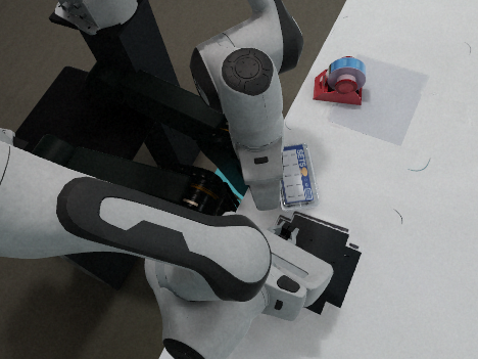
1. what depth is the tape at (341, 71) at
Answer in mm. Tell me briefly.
Around 838 mm.
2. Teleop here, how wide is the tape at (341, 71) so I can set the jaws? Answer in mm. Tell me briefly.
roughly 104 mm
